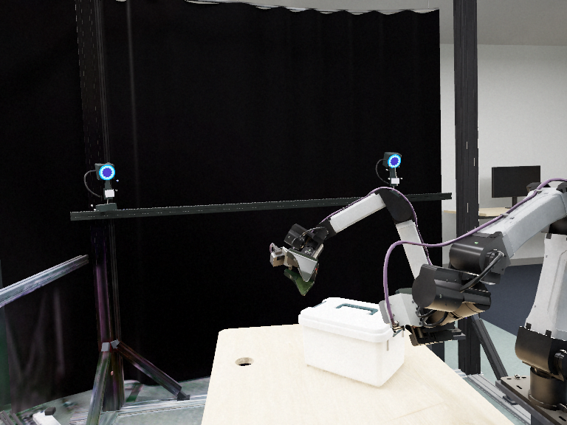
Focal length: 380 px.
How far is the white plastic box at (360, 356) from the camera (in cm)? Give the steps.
Actual size ~ 25.0 cm
Endpoints: (304, 354), (403, 358)
Size in pixels = sqrt((403 - 304)**2 + (358 - 354)**2) = 99 px
Distance from the camera = focal length * actual size / size in pixels = 380 * 25.0 / 99 = 96.0 cm
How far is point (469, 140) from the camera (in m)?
2.00
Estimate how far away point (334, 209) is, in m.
2.36
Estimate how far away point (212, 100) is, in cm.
215.3
